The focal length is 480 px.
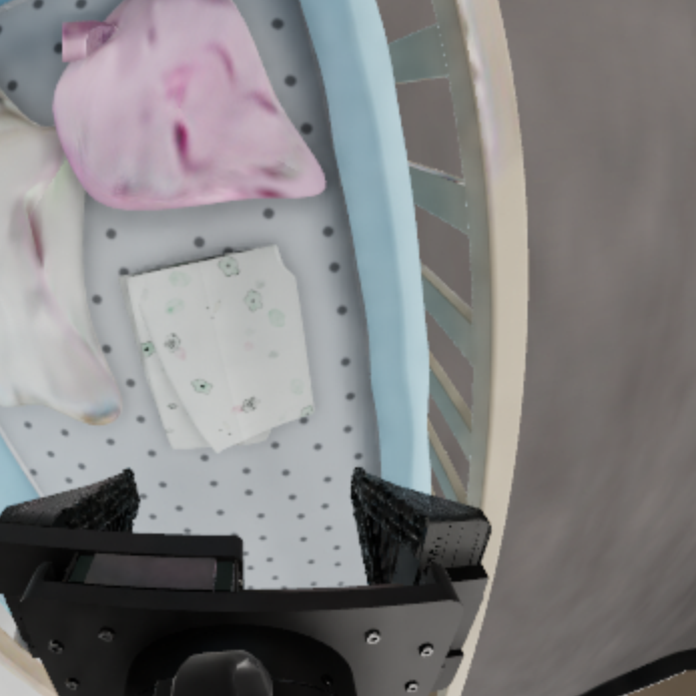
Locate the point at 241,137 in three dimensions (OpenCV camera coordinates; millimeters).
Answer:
(-67, -147, 305)

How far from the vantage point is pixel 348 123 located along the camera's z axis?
29.1cm

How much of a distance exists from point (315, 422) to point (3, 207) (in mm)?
350

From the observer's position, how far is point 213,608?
0.276 ft

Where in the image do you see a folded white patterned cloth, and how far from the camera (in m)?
(187, 343), 0.391 m

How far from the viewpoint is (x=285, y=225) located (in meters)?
0.380

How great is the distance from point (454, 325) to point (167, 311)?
229mm

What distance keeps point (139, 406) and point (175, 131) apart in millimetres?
266

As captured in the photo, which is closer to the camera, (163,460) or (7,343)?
(7,343)

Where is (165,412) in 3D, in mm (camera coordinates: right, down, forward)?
(-172, 60, 425)

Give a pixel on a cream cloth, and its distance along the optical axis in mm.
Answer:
[25, 291], 316 mm

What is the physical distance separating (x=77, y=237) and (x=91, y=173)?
0.067 meters

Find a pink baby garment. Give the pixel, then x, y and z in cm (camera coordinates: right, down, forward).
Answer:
(179, 59), at (-10.2, -19.8, 26.9)

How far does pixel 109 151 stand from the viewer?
0.279m

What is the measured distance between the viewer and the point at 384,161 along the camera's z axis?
0.868 ft

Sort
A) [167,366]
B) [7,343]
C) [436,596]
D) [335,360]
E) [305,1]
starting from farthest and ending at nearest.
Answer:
[335,360] > [167,366] > [7,343] > [305,1] > [436,596]

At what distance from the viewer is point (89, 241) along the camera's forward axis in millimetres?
348

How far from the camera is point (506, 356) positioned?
269mm

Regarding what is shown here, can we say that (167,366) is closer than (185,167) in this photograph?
No

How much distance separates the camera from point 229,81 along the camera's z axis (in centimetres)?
28.7
